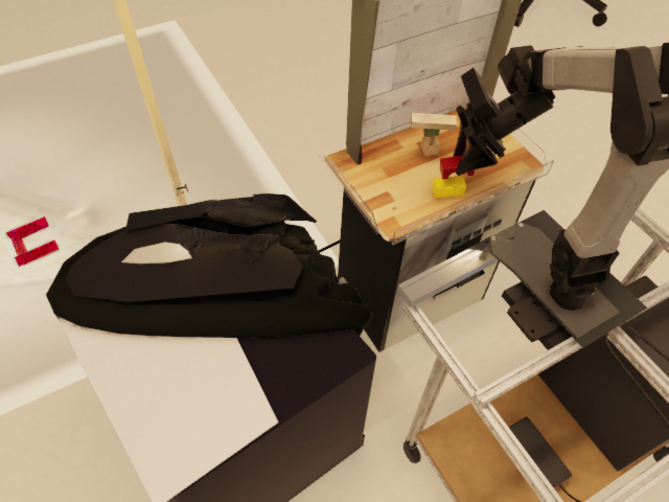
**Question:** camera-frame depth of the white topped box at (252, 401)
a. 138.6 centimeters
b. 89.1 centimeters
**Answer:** b

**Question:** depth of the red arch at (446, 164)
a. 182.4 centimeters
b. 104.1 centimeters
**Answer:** b

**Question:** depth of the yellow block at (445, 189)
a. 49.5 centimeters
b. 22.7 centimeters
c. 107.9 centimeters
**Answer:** c

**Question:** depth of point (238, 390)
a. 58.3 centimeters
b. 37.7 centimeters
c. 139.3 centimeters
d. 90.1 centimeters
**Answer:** d

